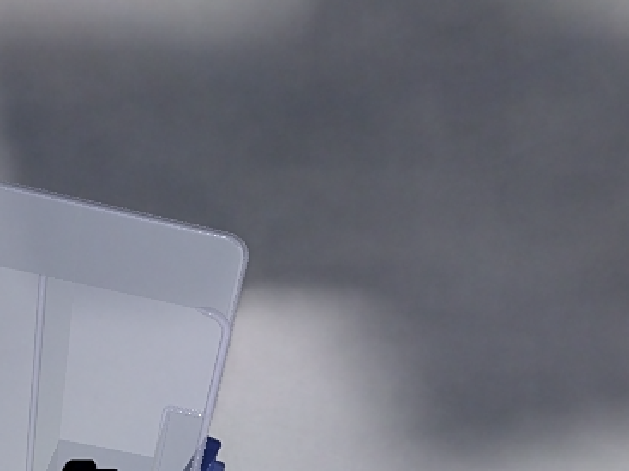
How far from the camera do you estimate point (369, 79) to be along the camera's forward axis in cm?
15.4

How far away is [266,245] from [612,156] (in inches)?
2.76

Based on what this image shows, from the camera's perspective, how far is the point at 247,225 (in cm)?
17.2

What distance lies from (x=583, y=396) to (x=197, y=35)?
11.6cm

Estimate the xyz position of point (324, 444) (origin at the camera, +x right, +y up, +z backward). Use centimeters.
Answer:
(0.3, -5.1, -20.4)

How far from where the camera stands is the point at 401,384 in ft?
0.63

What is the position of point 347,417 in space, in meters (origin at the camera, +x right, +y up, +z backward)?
(0.008, -0.043, -0.199)

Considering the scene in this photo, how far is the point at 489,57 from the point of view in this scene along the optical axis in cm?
15.0

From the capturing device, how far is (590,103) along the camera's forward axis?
0.505ft

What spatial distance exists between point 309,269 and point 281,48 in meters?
0.05

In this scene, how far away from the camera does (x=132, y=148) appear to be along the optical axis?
164mm

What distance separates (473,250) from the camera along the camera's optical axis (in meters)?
0.17

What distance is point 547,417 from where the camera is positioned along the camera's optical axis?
0.20m

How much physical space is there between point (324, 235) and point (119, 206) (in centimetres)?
4.1

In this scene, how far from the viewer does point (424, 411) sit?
0.20m

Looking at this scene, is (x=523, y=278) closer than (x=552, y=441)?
Yes

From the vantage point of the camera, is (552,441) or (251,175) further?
(552,441)

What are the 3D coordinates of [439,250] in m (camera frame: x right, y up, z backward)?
(0.026, -0.003, -0.173)

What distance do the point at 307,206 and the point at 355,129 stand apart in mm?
19

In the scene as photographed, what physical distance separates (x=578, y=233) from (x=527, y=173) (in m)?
0.02
